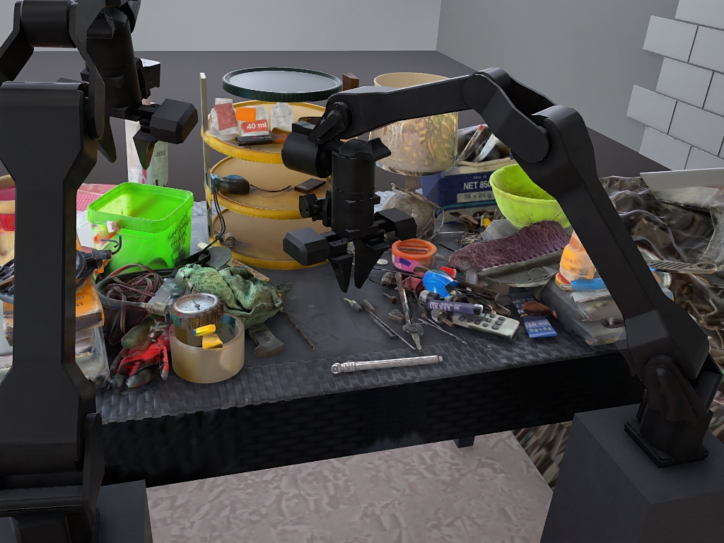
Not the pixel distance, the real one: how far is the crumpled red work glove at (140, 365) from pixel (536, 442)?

47.8 inches

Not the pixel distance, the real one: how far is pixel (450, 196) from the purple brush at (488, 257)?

9.5 inches

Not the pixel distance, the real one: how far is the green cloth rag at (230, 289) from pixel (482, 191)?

22.1 inches

